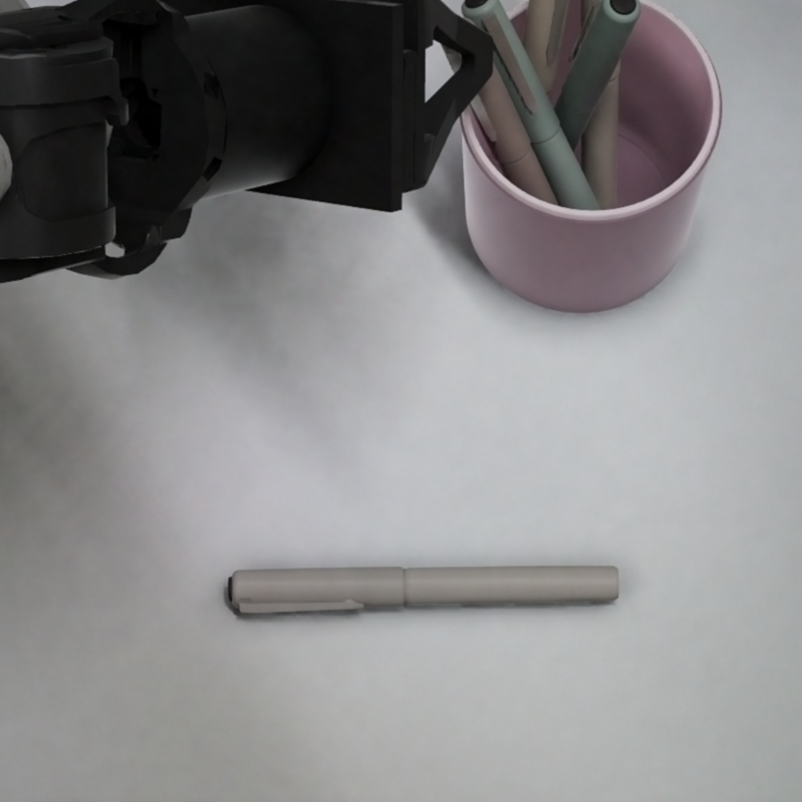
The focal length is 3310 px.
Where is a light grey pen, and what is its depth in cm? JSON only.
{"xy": [581, 580], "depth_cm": 117.7}
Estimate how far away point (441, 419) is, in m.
1.217
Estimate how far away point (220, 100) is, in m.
0.996
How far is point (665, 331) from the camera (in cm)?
122.8
